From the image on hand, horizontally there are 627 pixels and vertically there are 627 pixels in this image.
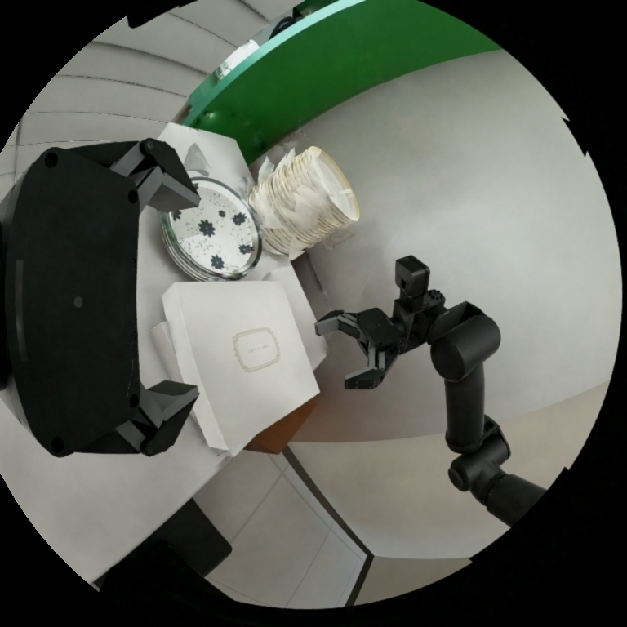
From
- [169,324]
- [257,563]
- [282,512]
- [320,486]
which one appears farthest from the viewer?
[320,486]

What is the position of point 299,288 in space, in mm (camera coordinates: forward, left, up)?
(602, 36, 62)

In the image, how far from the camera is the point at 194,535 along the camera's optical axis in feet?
1.776

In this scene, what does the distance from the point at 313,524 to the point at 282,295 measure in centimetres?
177.0

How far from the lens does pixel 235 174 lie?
505mm

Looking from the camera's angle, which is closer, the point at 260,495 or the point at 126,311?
the point at 126,311

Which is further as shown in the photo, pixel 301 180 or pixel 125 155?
pixel 301 180

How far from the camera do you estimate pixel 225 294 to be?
0.968 ft

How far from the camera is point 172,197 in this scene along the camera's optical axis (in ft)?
0.341

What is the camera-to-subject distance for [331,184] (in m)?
0.534

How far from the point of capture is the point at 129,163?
0.215ft

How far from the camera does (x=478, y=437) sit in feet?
1.096

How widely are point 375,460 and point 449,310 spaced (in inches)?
39.91

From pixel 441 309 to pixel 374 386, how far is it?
170mm

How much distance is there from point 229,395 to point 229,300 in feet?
0.388

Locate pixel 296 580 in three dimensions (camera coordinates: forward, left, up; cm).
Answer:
(91.8, 11.4, -182.2)

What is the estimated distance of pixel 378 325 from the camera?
0.362m
